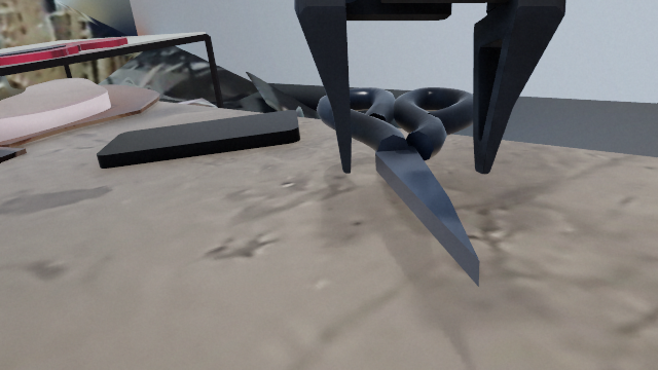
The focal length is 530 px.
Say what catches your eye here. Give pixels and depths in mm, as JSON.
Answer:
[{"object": "pale curved cutout", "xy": [82, 98], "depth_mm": 636}, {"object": "black phone", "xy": [233, 140], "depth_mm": 425}, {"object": "blue scissors", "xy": [451, 108], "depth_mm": 277}]

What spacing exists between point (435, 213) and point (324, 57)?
0.084 meters

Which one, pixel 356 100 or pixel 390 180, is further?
pixel 356 100

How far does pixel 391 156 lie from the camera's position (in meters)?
0.230

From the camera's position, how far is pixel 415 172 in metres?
0.209

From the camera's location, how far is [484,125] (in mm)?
241

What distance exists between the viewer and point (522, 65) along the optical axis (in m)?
0.217

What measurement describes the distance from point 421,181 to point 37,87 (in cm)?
71.0

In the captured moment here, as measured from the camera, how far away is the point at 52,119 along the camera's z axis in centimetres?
58.3

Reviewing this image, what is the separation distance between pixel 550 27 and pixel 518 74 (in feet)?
0.070

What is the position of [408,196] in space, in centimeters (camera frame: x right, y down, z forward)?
(2.9, 0.4, 19.6)

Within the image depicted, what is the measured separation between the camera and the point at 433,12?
252 millimetres

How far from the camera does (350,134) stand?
0.233m

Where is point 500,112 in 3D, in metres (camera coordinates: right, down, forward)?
(0.073, -0.031, 0.227)

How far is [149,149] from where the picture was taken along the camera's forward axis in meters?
0.422

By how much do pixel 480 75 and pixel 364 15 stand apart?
0.063 metres

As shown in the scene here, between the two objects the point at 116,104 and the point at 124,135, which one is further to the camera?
the point at 116,104

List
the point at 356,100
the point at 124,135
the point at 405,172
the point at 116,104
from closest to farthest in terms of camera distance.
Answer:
1. the point at 405,172
2. the point at 356,100
3. the point at 124,135
4. the point at 116,104
